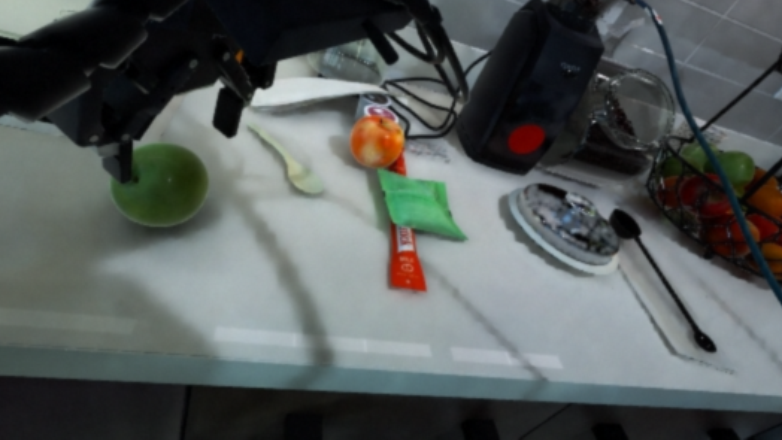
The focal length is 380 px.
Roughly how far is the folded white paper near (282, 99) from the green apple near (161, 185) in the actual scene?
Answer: roughly 271 mm
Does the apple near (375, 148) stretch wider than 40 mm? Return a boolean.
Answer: true
